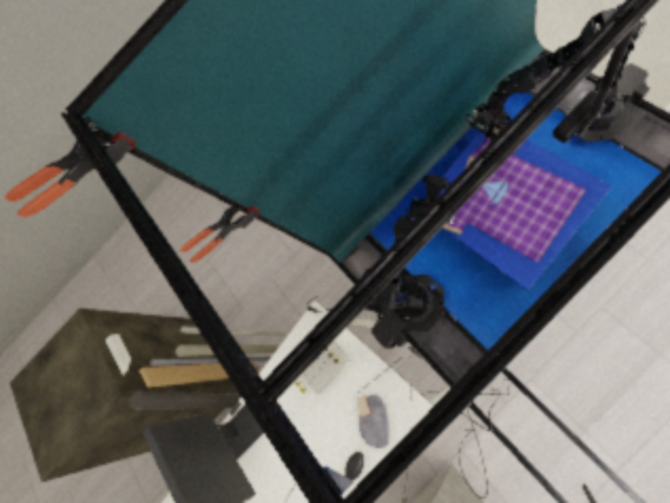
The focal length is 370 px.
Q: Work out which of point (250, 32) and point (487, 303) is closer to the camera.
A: point (250, 32)
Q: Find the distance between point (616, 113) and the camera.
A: approximately 44.2 in
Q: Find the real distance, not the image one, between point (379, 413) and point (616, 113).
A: approximately 51.7 in
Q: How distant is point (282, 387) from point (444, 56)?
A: approximately 44.7 in
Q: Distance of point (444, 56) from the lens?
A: approximately 45.0 in
